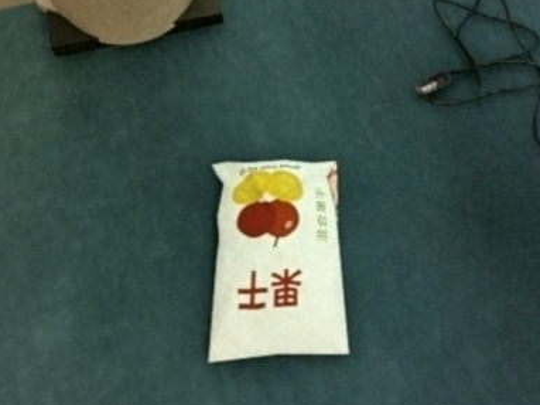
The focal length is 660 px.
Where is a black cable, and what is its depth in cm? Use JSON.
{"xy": [443, 80], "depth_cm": 60.6}
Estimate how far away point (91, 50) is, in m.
0.652
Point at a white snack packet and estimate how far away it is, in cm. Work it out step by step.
Pixel: (284, 224)
Opposite edges: (266, 161), (278, 353)
Size in pixels = sqrt((278 - 266)^2 + (353 - 161)^2) = 192 px
Physical size: about 15.7 cm
Depth = focal length * physical size / size in pixels = 660 * 15.7 / 192 = 54.0 cm
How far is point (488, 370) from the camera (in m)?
0.527
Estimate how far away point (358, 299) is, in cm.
55.3
